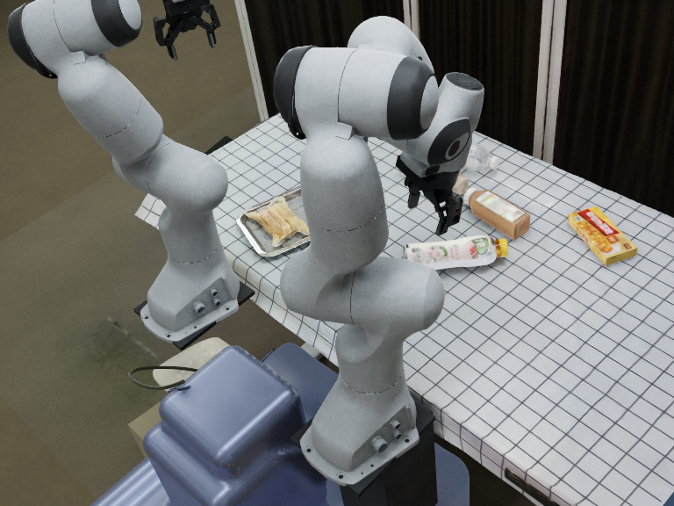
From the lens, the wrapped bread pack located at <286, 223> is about 1.81 m away.
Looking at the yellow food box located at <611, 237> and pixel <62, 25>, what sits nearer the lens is pixel <62, 25>.
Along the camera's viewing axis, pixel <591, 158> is 2.37 m out.
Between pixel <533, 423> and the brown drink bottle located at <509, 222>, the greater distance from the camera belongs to the brown drink bottle located at <509, 222>.
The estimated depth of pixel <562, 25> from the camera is 2.09 m.
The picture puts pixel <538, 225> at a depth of 1.76 m.
